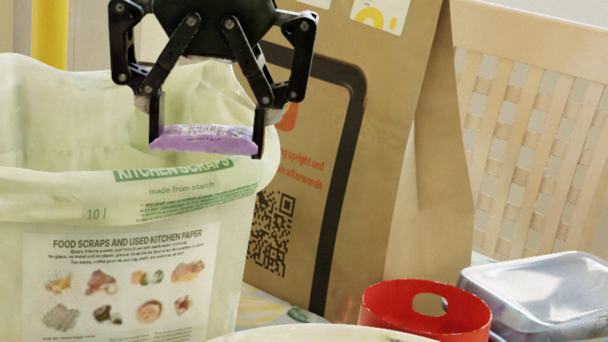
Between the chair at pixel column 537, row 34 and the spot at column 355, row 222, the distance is 0.914 meters.
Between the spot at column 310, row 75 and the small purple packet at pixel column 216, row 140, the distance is 0.334 meters.
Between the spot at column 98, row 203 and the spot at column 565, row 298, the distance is 0.471 meters.
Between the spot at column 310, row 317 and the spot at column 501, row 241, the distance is 0.855 meters.
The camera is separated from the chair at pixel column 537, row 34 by 1.832 meters.
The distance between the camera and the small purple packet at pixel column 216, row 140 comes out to 0.743 meters.
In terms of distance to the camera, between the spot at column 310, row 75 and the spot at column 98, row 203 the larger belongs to the spot at column 310, row 75.
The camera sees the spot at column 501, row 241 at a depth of 1.864 meters.
